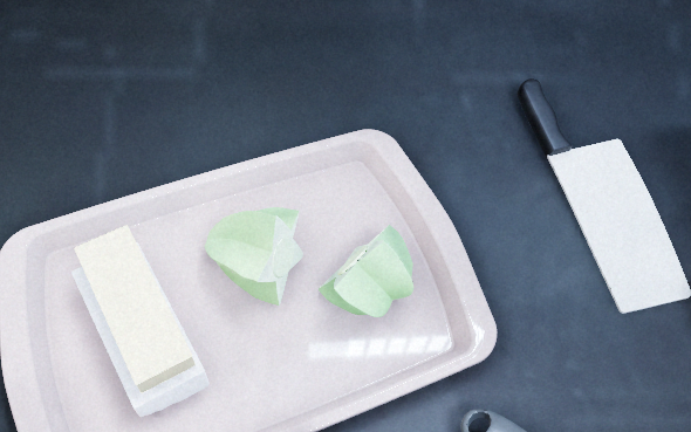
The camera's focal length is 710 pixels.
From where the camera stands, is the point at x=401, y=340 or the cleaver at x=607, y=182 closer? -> the point at x=401, y=340
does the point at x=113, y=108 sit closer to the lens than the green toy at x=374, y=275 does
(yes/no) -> no
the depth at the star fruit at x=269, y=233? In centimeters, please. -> 33.3 centimeters
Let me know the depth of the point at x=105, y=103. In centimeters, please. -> 42.1 centimeters
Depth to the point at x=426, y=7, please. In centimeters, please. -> 47.9 centimeters
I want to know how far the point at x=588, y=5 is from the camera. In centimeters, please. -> 48.9 centimeters
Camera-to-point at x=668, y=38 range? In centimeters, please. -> 47.6 centimeters
